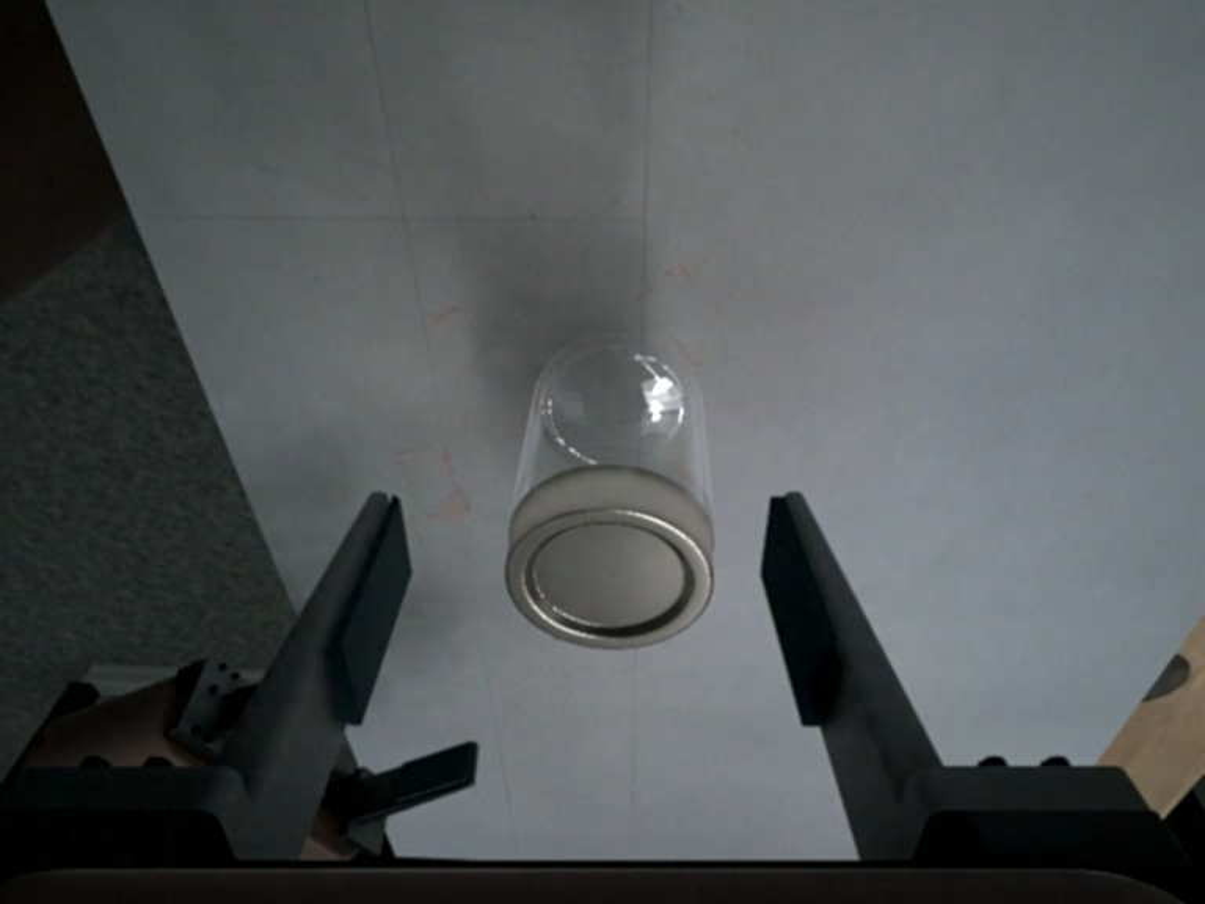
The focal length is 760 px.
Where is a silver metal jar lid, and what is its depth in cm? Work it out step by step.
Location: (595, 575)
Edges: (507, 557), (711, 557)
Apparent span = 711 - 507 = 204 px
Physical span ≈ 6.7 cm
Distance from the camera = focal length · physical span / apparent span = 760 · 6.7 / 204 = 25.0 cm
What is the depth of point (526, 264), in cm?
30.1
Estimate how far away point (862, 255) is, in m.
0.292
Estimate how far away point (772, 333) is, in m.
0.315
